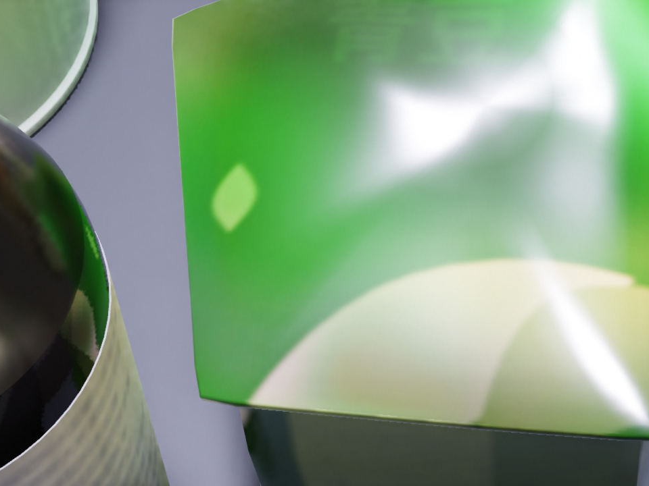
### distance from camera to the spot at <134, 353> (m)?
Approximately 0.453 metres.

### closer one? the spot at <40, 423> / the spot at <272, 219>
The spot at <40, 423>.

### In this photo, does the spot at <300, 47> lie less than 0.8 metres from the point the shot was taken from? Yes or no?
Yes.

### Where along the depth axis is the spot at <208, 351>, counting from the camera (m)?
Approximately 0.362 metres.

